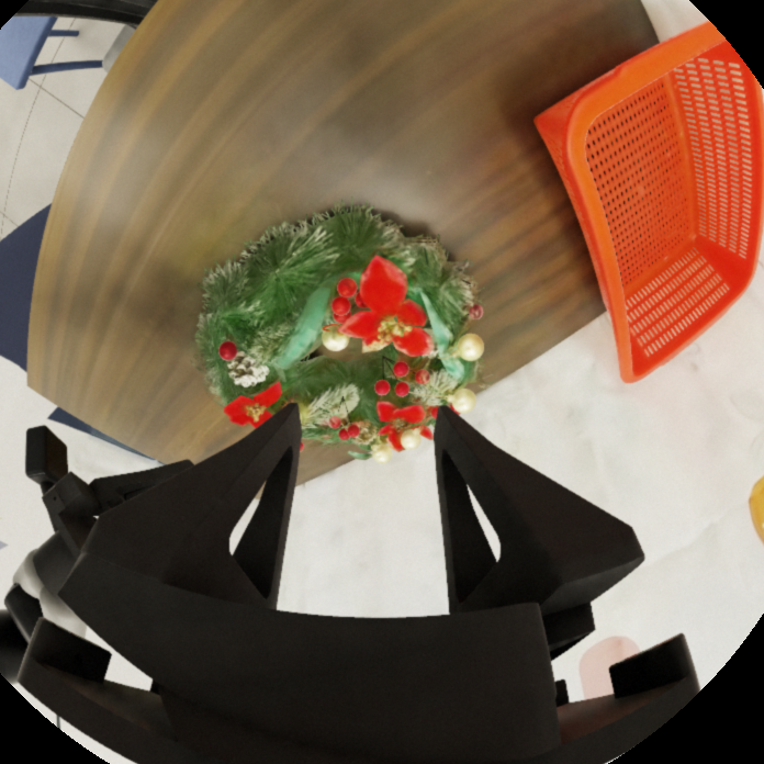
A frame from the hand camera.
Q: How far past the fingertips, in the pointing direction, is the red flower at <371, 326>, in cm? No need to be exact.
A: 14 centimeters.
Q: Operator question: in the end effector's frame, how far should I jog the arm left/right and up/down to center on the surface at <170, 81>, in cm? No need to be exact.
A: Shift 15 centimeters to the left and 17 centimeters up.
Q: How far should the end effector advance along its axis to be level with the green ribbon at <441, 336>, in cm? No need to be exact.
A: About 17 centimeters.
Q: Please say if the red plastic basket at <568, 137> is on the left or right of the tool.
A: The red plastic basket at <568, 137>? right.
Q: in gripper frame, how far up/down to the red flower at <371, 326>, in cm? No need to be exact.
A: The gripper should go 4 centimeters down.
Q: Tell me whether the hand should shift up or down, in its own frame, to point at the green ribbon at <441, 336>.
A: It's down.
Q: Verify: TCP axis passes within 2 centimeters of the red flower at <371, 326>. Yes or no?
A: No
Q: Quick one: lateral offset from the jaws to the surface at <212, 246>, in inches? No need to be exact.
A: It's 6 inches to the left.
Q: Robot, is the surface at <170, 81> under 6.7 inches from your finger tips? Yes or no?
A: No
